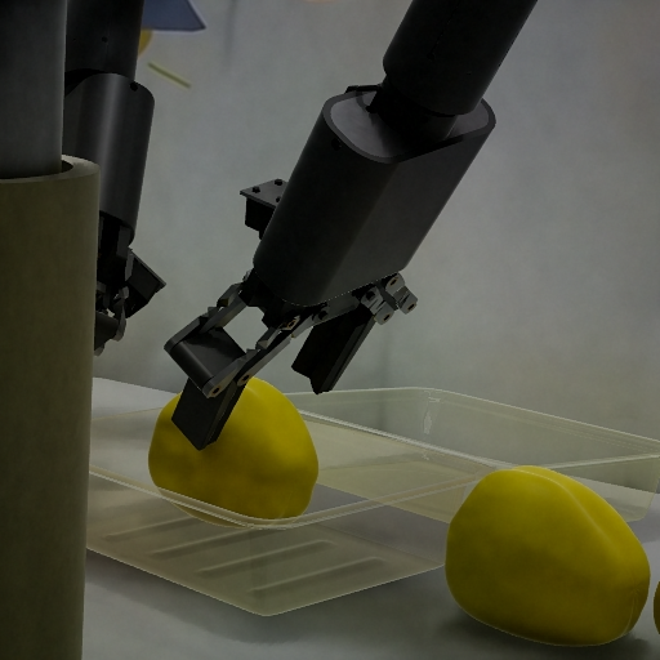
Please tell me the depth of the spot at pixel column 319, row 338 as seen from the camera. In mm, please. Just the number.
925
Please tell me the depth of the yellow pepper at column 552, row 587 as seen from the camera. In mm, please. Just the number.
752
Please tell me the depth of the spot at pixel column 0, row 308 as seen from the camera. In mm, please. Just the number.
399
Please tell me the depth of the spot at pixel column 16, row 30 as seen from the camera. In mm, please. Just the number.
405
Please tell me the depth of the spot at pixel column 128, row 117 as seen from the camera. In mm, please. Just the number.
968
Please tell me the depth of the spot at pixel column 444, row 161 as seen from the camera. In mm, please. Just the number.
792
